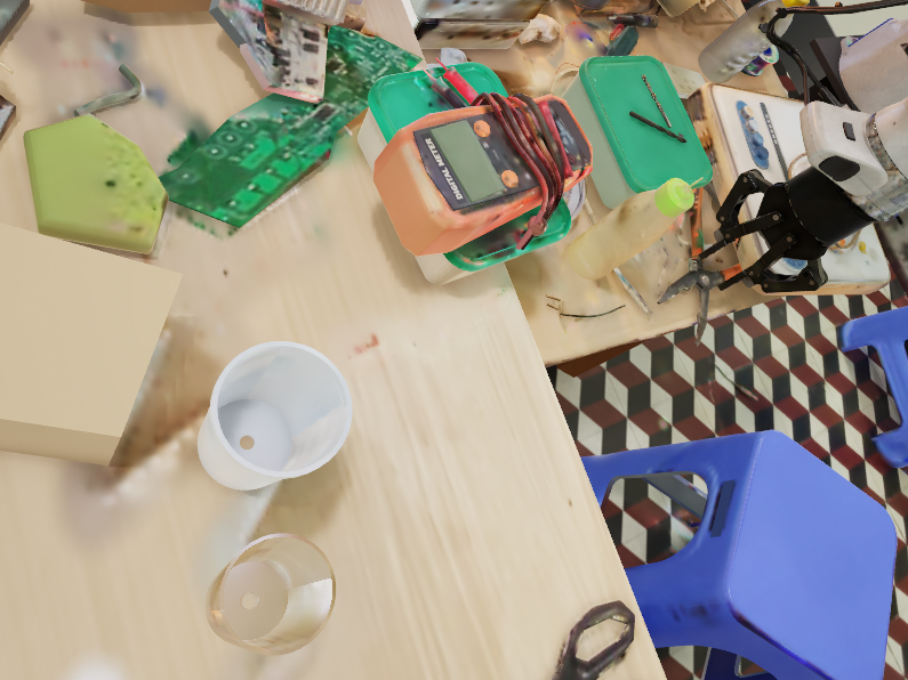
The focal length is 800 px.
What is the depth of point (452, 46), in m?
0.866
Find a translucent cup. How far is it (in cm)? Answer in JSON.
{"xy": [276, 569], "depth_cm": 51.3}
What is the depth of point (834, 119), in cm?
69.4
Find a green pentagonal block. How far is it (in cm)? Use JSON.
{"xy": [127, 202], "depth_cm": 53.7}
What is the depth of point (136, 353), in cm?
45.1
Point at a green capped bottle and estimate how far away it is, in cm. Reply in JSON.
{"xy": [599, 240], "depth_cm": 79.1}
